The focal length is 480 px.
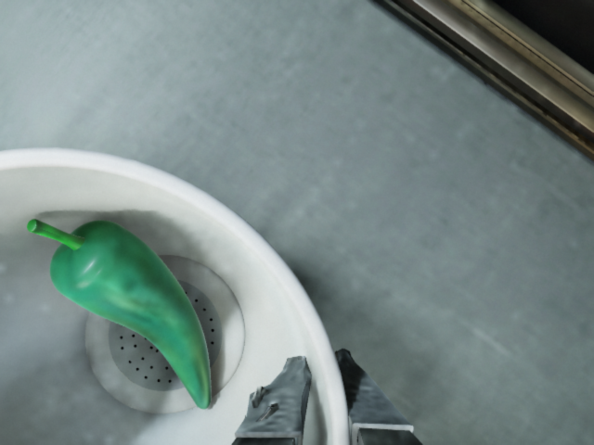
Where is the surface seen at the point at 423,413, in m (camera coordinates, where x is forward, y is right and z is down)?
(0.209, 0.056, 0.084)

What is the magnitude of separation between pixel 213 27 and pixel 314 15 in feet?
0.147

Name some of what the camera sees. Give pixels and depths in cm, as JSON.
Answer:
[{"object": "green chili pepper", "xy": [88, 267], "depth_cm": 14.7}]

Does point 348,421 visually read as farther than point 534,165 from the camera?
No

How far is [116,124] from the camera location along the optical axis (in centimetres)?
21.0

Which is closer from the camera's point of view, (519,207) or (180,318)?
(180,318)

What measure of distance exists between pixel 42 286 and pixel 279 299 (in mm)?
91

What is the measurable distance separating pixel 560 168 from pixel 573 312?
0.064 metres

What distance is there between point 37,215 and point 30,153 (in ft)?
0.173

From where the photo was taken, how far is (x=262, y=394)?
4.11 inches

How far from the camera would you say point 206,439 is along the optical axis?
0.189 meters

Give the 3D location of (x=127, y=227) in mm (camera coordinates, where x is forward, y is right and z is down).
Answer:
(181, -65, 2)

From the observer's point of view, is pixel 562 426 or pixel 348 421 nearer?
pixel 348 421

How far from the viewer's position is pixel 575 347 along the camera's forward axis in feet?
0.688

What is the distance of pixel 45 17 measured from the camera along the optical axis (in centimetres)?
21.0

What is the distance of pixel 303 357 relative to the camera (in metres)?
0.121

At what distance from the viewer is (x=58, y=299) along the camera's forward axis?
18.7cm

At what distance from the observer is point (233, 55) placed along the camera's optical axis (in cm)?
21.1
